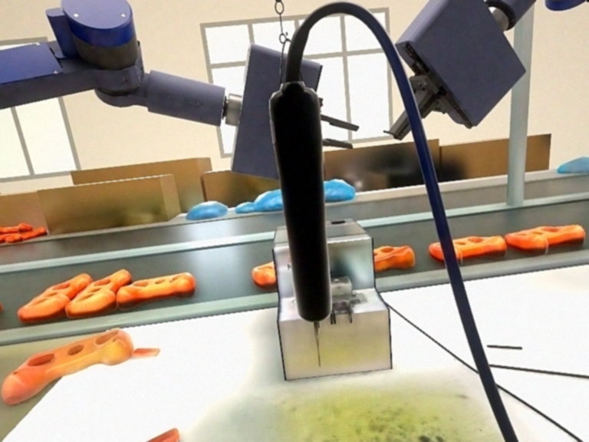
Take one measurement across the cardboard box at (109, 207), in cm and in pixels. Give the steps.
Real size ≈ 22.1 cm
Opposite edges: (106, 181), (112, 227)
Size in pixels = sqrt((112 - 106)^2 + (227 - 181)^2) = 46 px
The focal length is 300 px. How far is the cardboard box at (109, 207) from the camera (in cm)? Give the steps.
Depth = focal length * real size / size in pixels = 300 * 22.1 / 46 = 144.1 cm
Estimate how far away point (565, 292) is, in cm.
46.3
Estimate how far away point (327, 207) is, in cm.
138.7
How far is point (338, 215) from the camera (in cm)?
119.8
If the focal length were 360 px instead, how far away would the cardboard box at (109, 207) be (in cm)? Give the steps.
Depth = focal length * real size / size in pixels = 360 * 22.1 / 46 = 173.0 cm
